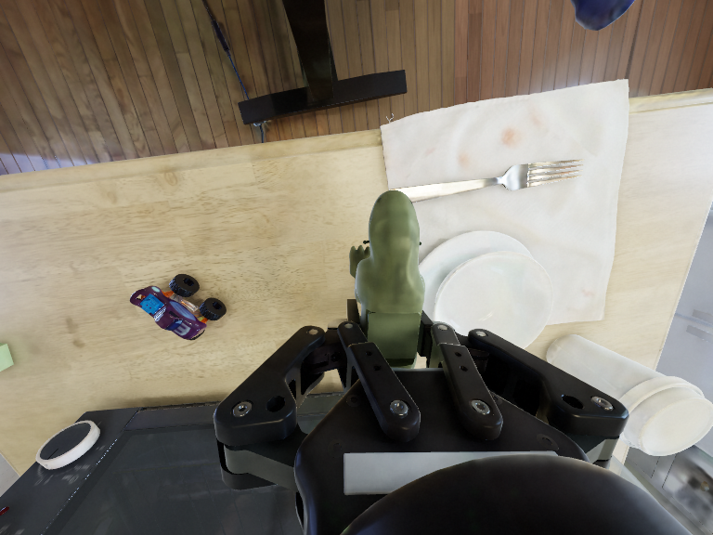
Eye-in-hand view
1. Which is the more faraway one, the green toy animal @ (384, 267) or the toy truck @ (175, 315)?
toy truck
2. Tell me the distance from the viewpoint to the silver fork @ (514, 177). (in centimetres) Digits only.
26
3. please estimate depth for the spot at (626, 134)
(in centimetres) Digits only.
25
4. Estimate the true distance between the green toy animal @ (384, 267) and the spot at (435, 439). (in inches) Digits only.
3
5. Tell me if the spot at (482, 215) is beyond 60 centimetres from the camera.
No.
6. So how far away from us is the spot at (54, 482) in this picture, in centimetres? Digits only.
23
